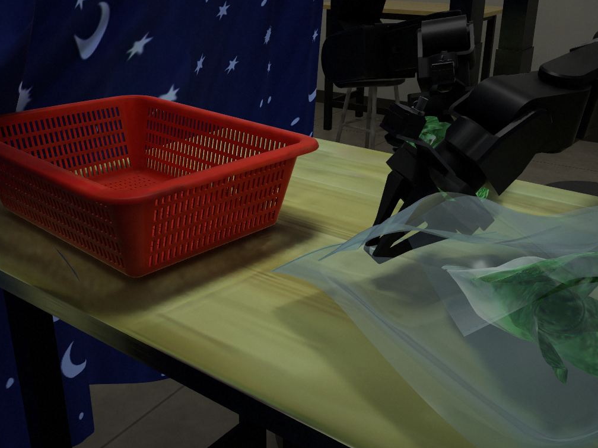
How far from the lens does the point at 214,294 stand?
613 mm

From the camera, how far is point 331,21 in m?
1.18

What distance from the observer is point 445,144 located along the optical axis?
606 mm

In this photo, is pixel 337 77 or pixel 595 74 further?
pixel 337 77

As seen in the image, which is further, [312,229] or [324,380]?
[312,229]

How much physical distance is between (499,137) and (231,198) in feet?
0.87

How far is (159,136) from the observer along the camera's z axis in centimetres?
89.3

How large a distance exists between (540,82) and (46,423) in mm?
732

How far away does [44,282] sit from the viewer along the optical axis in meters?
0.63

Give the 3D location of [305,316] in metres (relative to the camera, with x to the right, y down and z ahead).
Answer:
(0.006, 0.080, 0.580)

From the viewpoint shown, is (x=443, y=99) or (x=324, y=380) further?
(x=443, y=99)

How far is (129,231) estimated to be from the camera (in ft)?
1.96

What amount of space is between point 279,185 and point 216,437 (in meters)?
0.98

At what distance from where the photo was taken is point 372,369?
1.665 ft

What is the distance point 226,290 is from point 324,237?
159 millimetres

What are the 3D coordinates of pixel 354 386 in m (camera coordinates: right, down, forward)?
(0.041, 0.119, 0.488)

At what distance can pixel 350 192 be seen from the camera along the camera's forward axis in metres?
0.87
